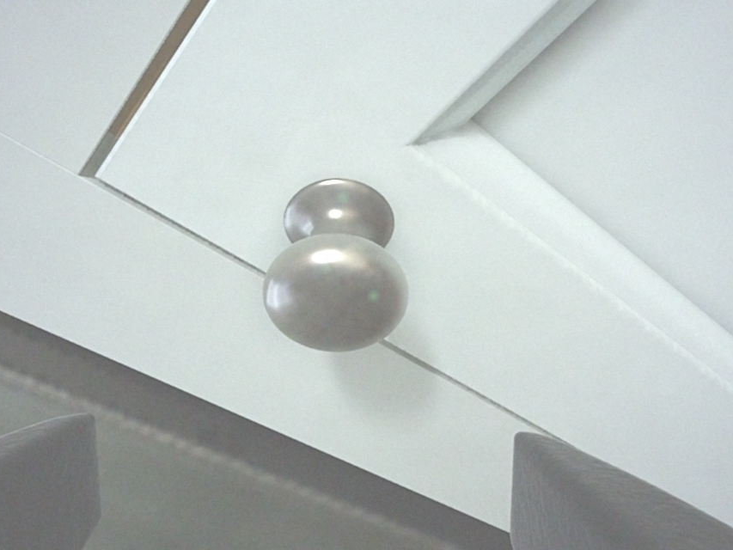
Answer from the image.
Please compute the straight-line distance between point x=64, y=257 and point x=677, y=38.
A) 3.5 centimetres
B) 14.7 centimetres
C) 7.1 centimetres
B
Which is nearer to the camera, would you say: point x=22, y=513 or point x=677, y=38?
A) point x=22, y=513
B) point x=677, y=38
A
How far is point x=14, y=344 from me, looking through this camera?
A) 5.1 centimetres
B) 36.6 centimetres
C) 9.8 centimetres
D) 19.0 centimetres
D
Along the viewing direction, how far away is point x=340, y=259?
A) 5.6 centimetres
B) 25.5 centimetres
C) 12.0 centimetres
C
